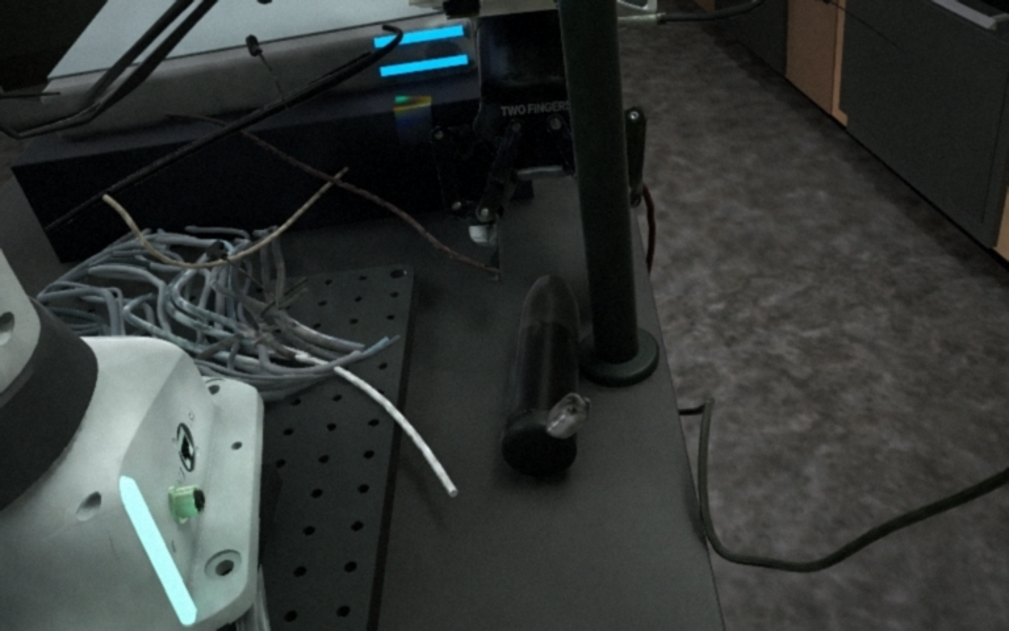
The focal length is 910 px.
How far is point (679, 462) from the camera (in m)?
0.490
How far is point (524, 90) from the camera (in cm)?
57.7
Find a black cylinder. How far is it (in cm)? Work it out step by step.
Location: (528, 442)
Endpoints: (511, 371), (577, 380)
Size in the image = √((577 - 511)² + (380 - 371)²) = 67 px
Real size ≈ 3.8 cm
Distance from the camera = focal length · real size / size in the image = 910 · 3.8 / 67 = 51.6 cm
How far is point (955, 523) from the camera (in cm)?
157.8
